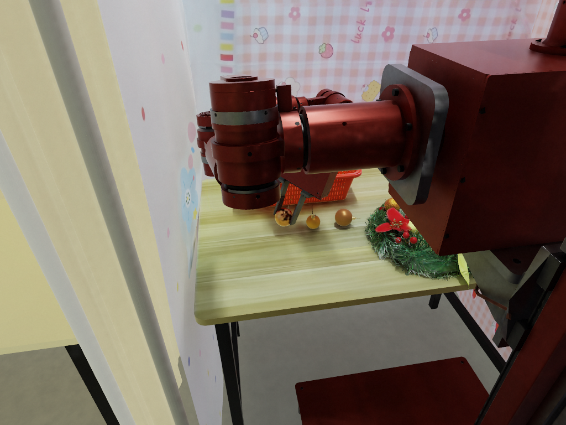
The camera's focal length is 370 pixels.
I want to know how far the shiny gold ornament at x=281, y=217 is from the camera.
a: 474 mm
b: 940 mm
b

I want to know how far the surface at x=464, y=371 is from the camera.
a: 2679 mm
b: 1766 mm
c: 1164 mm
c

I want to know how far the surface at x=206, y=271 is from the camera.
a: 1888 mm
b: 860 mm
b

